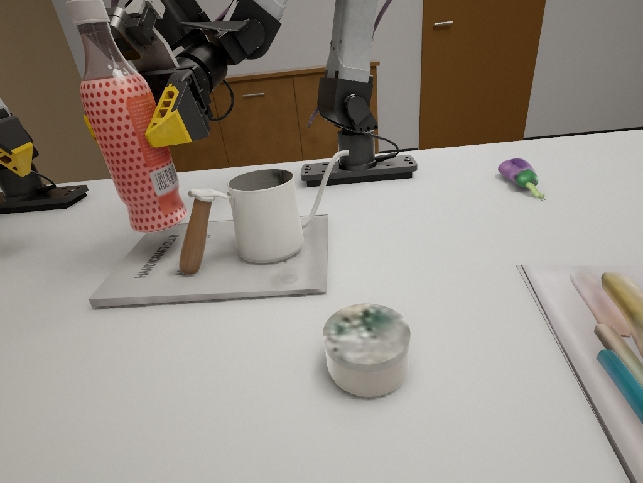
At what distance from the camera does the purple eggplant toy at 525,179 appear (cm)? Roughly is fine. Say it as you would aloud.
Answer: fifty centimetres
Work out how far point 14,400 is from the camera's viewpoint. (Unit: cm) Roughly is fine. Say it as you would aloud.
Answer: twenty-seven centimetres
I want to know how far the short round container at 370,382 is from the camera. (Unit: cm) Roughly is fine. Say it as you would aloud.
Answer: twenty-three centimetres
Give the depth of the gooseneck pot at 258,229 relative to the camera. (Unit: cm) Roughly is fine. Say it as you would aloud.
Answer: thirty-seven centimetres
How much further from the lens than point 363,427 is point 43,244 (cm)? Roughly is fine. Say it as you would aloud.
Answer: thirty centimetres
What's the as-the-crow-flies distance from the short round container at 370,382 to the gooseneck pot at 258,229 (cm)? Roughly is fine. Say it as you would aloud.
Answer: twenty centimetres
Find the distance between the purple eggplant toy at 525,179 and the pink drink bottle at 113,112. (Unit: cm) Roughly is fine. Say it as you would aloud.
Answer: fifty-one centimetres
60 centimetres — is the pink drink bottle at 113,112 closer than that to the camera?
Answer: yep
